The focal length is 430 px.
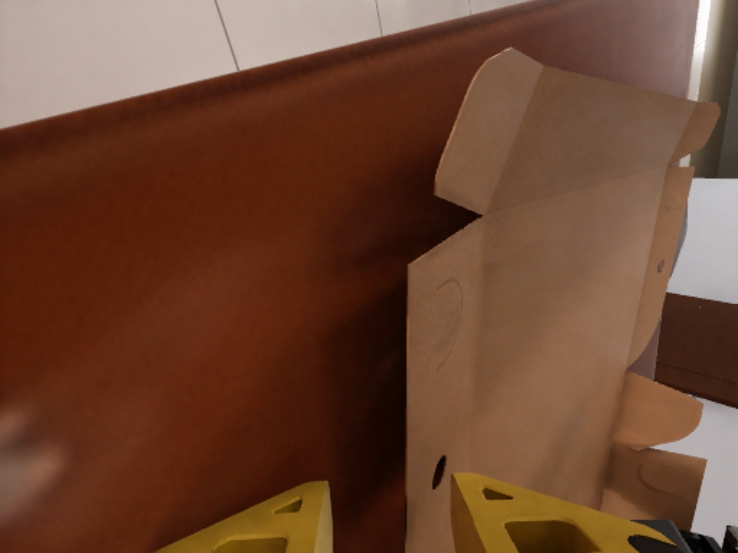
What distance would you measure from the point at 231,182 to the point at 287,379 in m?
0.035

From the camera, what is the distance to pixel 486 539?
0.062 m

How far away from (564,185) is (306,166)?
0.094 m

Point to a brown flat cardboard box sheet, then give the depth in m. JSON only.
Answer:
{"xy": [596, 177], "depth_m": 0.152}

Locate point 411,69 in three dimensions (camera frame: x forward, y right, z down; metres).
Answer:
(0.085, 0.008, -0.041)

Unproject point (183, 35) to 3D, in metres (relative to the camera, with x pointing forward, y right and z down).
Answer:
(0.704, -0.301, -0.392)

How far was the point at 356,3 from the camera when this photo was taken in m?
0.944

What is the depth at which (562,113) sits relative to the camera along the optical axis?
0.355ft

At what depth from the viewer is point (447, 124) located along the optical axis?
0.097m

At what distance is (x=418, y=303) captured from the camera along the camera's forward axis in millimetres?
79

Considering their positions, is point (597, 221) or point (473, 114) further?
point (597, 221)

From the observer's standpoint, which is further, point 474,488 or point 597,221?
point 597,221

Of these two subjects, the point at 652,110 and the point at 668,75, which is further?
the point at 668,75

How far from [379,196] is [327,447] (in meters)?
0.051

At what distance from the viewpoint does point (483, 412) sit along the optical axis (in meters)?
0.127

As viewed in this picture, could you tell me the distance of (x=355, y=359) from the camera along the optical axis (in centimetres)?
8.9

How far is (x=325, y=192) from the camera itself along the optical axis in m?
0.075

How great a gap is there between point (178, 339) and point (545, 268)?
11.4 centimetres
